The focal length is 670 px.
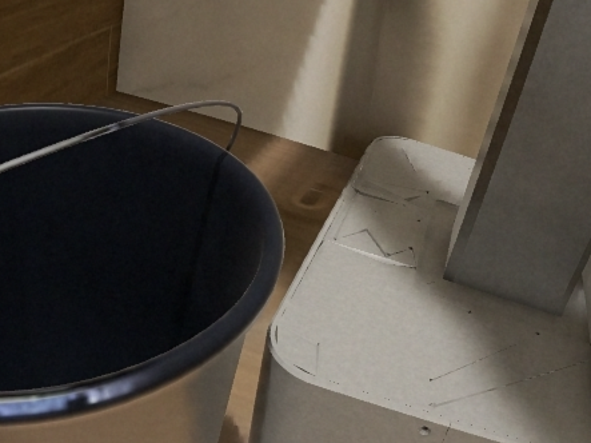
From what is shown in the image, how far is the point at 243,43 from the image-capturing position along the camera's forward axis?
4.503 feet

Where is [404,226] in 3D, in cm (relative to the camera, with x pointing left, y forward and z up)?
(-11.2, 68.3, -0.4)

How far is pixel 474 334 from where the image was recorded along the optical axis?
54.7 cm

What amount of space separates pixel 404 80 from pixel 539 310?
78.6 cm

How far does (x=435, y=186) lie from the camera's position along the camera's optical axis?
77.9 cm

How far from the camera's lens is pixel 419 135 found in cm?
133.9

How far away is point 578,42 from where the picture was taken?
0.484 meters

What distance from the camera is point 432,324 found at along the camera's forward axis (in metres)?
0.549

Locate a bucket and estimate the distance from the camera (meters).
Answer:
[110,288], 0.613 meters

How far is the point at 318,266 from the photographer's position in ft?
1.957

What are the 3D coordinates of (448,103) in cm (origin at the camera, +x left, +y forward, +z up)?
(-29.7, 128.9, 23.6)

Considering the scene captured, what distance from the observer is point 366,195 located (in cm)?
73.0

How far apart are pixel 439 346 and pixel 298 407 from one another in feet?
0.419
